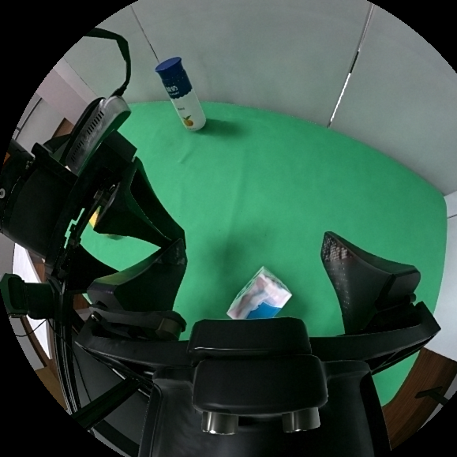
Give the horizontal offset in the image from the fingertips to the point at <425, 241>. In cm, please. 38.8 cm right
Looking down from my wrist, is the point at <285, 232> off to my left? nope
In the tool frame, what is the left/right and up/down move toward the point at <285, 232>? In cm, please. 5.4 cm right; 7.1 cm down
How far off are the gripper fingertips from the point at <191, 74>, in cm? about 41.7 cm
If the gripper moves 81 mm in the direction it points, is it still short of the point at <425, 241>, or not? yep
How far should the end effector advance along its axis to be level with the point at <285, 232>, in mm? about 148 mm
